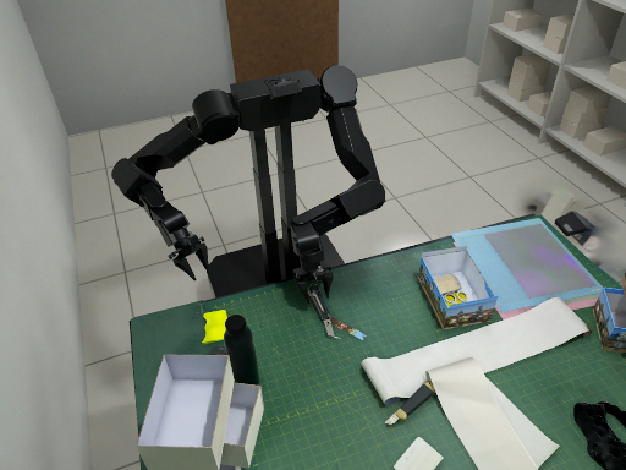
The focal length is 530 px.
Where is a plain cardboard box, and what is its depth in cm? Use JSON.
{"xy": [192, 383], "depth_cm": 116.6}
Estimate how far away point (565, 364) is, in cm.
140.0
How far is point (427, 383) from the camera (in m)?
1.342
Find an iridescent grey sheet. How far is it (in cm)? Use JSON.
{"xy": [542, 269], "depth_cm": 165.4}
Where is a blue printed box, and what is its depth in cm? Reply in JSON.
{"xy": [456, 264], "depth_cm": 163.9}
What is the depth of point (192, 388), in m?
1.157
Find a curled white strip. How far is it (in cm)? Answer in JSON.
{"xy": [482, 410], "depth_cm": 129.7}
